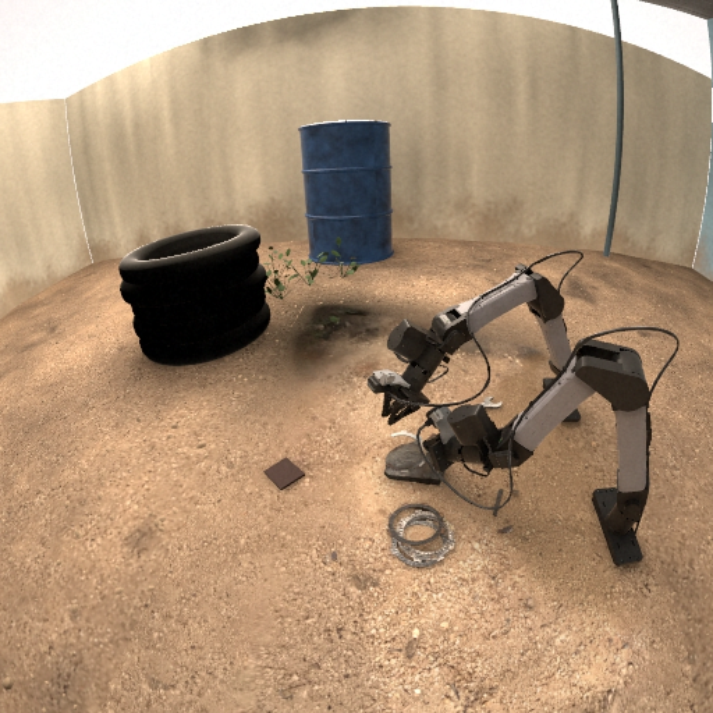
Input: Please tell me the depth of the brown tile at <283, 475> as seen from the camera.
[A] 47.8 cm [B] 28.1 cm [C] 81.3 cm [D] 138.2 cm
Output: [C] 81.3 cm
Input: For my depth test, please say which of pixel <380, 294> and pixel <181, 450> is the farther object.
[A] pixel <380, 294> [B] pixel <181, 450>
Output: [A] pixel <380, 294>
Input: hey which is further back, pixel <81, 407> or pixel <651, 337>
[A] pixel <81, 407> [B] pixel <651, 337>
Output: [B] pixel <651, 337>
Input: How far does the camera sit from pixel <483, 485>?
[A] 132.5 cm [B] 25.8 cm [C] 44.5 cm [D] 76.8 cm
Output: [D] 76.8 cm
